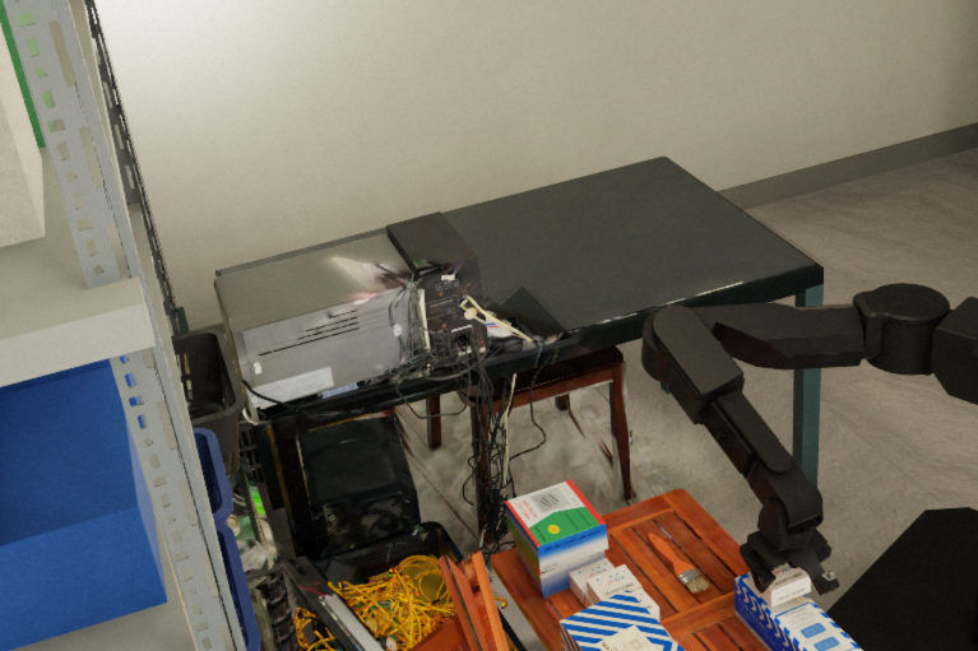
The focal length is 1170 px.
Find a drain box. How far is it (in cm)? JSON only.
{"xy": [555, 539], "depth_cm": 198.7}
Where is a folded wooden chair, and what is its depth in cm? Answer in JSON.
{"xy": [474, 609], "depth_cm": 176.2}
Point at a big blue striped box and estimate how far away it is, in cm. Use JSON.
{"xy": [626, 649], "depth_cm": 172.9}
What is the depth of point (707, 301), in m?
2.405
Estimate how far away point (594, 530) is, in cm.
200.3
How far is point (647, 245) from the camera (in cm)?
263.3
